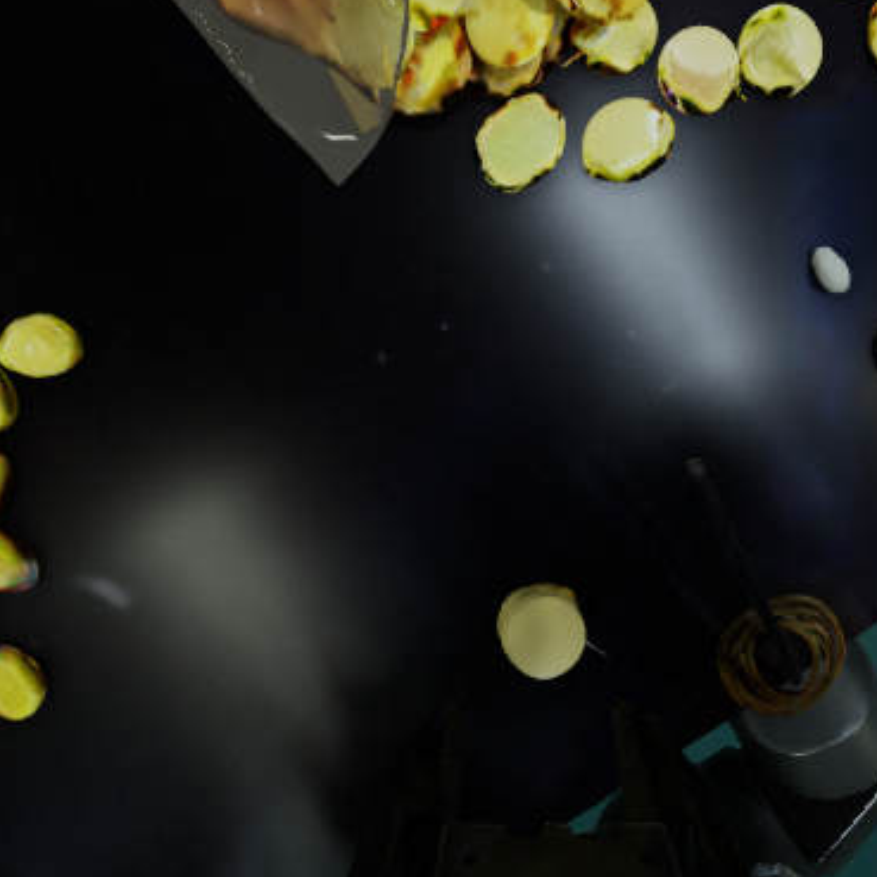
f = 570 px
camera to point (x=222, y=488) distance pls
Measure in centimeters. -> 23.9 cm
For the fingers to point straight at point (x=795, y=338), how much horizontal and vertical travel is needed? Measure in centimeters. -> right by 10.9 cm / up by 10.8 cm
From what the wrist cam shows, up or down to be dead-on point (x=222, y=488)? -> up
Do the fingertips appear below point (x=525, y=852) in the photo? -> no
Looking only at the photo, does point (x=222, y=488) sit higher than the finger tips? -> yes
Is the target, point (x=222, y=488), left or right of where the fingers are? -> left
